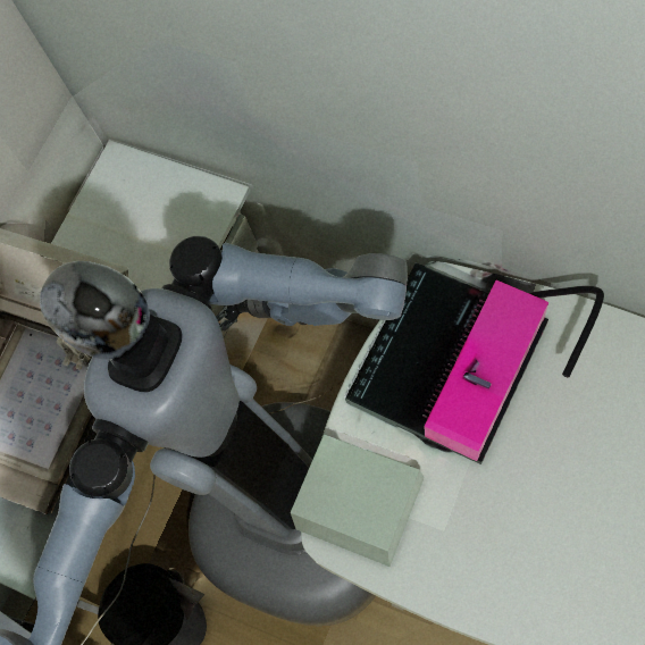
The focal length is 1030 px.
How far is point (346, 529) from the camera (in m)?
2.12
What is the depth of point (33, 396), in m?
2.37
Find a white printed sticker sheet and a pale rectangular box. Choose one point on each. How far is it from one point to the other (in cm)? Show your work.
White printed sticker sheet: pixel (16, 420), depth ≈ 235.0 cm
Pale rectangular box: pixel (351, 502), depth ≈ 213.7 cm
Difference across the image ≈ 77.3 cm
Depth difference = 235.0 - 213.7 = 21.3 cm
Straight-line distance = √(difference across the image² + depth difference²) = √(77.3² + 21.3²) = 80.2 cm
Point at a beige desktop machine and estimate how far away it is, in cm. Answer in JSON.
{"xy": [30, 267], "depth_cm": 233.8}
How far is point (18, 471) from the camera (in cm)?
231.0
